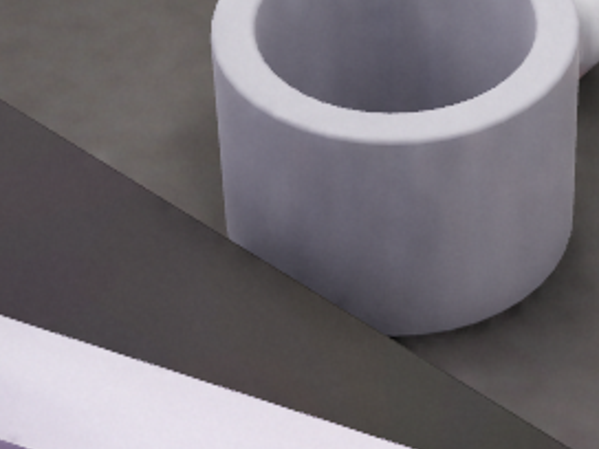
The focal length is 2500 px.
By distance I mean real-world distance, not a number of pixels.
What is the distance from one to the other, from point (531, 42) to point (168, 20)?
0.254 feet

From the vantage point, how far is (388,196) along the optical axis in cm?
32.7

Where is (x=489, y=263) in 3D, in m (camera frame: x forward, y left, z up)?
(0.339, -0.026, -0.005)

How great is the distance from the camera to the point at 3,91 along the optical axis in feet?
1.279

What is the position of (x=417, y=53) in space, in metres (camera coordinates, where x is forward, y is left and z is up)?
(0.367, -0.017, 0.025)

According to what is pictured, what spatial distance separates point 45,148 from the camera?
357 millimetres

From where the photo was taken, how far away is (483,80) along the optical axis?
0.365 metres

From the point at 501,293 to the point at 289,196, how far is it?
1.33 inches

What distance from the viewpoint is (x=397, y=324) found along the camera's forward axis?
0.343m

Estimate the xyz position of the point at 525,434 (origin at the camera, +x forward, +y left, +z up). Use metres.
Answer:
(0.313, -0.028, -0.026)

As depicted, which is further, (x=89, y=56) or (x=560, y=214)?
(x=89, y=56)

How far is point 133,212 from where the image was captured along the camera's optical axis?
347 millimetres

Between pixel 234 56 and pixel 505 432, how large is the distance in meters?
0.063

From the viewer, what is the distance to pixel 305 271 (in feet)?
1.121

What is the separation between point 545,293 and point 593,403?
0.072ft

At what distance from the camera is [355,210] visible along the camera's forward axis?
0.330 meters

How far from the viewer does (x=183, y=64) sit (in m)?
0.393
